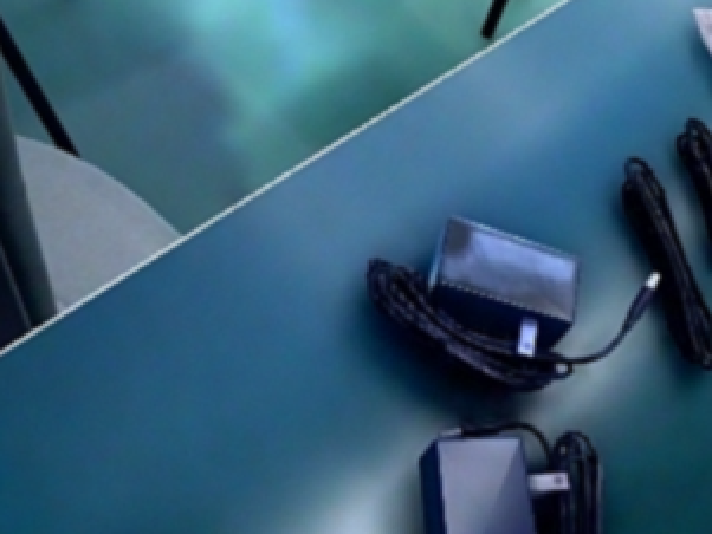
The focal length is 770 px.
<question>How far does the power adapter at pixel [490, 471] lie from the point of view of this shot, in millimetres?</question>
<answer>254</answer>
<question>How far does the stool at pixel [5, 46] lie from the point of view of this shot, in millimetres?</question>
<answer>924</answer>
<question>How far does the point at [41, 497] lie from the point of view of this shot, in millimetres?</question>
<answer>257</answer>
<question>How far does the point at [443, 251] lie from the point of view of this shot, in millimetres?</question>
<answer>295</answer>
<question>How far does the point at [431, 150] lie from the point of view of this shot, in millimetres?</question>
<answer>350</answer>
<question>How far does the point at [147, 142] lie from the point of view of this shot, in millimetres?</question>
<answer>1223</answer>
